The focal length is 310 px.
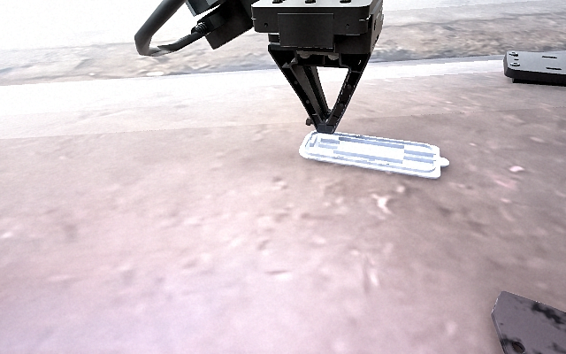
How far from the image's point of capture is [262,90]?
0.404 m

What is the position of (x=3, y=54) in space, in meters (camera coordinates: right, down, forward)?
(-0.583, -0.256, 0.652)

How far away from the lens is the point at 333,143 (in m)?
0.272

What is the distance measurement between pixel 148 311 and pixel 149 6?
1.023m

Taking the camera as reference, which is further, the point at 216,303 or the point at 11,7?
the point at 11,7

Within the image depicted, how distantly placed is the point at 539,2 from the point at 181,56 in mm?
790

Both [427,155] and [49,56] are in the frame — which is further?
[49,56]

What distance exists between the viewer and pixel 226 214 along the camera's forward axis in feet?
0.714

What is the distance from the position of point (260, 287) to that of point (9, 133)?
33.9 centimetres

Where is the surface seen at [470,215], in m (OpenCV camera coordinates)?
(0.123, 0.025, 0.204)

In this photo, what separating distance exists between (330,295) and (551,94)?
343 mm

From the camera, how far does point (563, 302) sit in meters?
0.156

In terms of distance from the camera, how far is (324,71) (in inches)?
19.61

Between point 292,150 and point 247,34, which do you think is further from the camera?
point 247,34

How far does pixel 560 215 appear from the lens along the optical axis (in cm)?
19.9

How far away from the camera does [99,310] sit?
0.168m

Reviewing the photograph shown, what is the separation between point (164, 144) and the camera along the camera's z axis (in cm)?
29.3
